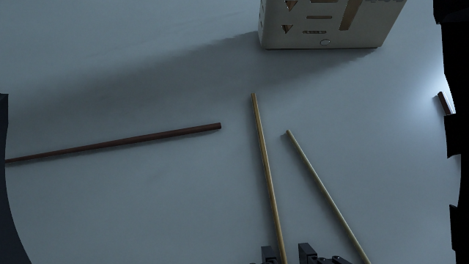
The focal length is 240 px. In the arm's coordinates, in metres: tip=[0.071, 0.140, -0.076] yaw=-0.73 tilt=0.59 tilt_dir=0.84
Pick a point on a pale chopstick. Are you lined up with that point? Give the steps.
Pale chopstick: pixel (335, 210)
Spot straight below the gripper: (280, 261)
Error right in the image ≈ 0.060 m
Error up in the image ≈ 0.038 m
Image right, in the arm's axes = (cos(yaw), sin(yaw)) = (cos(-0.73), sin(-0.73)) = (0.745, -0.667)
Image up, in the arm's axes = (-sin(yaw), cos(yaw)) = (0.667, 0.745)
Move = error right · image right + error up · image up = 0.060 · (0.745, -0.667) + 0.038 · (0.667, 0.745) = (0.070, -0.012) m
Target = tip + move = (0.071, 0.140) + (0.070, -0.012) = (0.141, 0.128) m
Distance to move = √(0.070² + (-0.012)²) = 0.071 m
Lined up (within 0.02 m)? 0.071 ≥ 0.02, so no
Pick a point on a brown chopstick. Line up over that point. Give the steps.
Brown chopstick: pixel (440, 96)
Spot straight below the gripper: (280, 261)
Error right in the image ≈ 0.258 m
Error up in the image ≈ 0.180 m
Image right, in the arm's axes = (cos(yaw), sin(yaw)) = (cos(-0.73), sin(-0.73)) = (0.745, -0.667)
Image up, in the arm's axes = (-sin(yaw), cos(yaw)) = (0.667, 0.745)
Move = error right · image right + error up · image up = 0.258 · (0.745, -0.667) + 0.180 · (0.667, 0.745) = (0.312, -0.038) m
Target = tip + move = (0.071, 0.140) + (0.312, -0.038) = (0.383, 0.102) m
Distance to move = √(0.312² + (-0.038)²) = 0.314 m
Already lined up (within 0.02 m)? 0.314 ≥ 0.02, so no
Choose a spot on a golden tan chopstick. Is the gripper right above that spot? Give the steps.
Golden tan chopstick: pixel (253, 100)
Spot straight below the gripper: (280, 261)
Error right in the image ≈ 0.000 m
Error up in the image ≈ 0.192 m
Image right, in the arm's axes = (cos(yaw), sin(yaw)) = (cos(-0.73), sin(-0.73)) = (0.745, -0.667)
Image up, in the arm's axes = (-sin(yaw), cos(yaw)) = (0.667, 0.745)
Move = error right · image right + error up · image up = 0.000 · (0.745, -0.667) + 0.192 · (0.667, 0.745) = (0.128, 0.143) m
Target = tip + move = (0.071, 0.140) + (0.128, 0.143) = (0.199, 0.283) m
Distance to move = √(0.128² + 0.143²) = 0.192 m
Lined up (within 0.02 m)? 0.192 ≥ 0.02, so no
